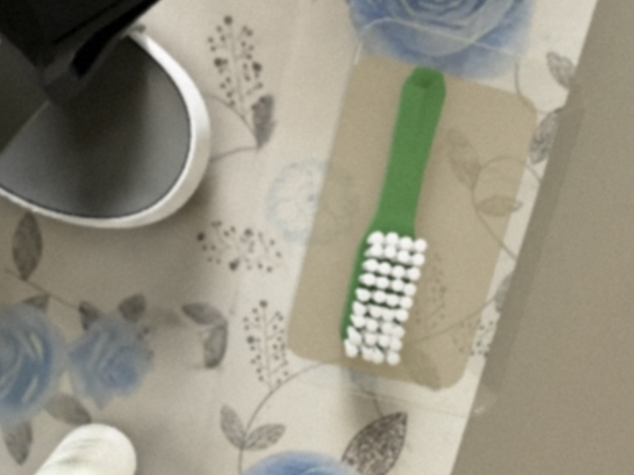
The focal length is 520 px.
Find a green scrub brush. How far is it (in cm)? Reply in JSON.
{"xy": [400, 199], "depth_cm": 26.8}
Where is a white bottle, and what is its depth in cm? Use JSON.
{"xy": [92, 454], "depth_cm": 24.7}
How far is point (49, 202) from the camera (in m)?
0.243
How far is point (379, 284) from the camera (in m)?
0.258
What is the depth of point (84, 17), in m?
0.115
